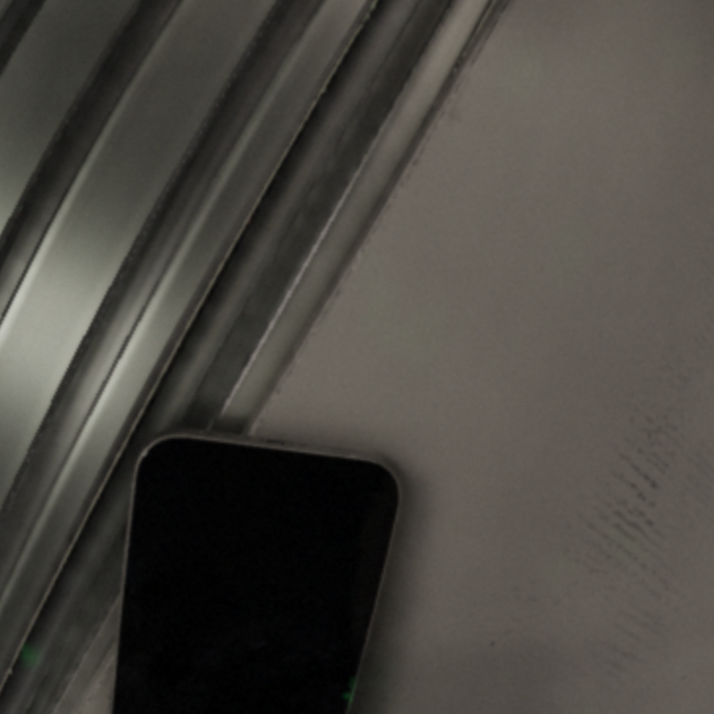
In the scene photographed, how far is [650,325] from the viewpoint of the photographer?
0.645 feet

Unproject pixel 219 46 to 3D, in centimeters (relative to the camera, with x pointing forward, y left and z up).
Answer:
(14.6, 3.0, 7.5)

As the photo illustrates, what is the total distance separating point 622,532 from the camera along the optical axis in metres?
0.20

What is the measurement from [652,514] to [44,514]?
0.19 meters

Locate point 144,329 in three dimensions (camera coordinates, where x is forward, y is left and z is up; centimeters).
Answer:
(15.0, 4.9, 0.7)

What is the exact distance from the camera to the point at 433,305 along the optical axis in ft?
0.59

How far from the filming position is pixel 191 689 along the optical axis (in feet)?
0.55

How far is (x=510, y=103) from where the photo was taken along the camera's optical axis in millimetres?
178

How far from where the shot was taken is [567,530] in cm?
19.9

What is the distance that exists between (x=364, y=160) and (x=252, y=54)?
4.6 centimetres

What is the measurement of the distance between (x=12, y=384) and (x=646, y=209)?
186mm

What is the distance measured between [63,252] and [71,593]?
0.11 metres

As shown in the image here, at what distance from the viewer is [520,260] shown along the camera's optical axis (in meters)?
0.18

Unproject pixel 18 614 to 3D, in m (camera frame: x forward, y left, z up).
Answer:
(0.150, 0.088, -0.068)

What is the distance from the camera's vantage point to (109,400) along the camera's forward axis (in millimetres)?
150

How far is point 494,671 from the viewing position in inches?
7.89

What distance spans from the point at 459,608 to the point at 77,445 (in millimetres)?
123

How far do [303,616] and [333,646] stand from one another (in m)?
0.01
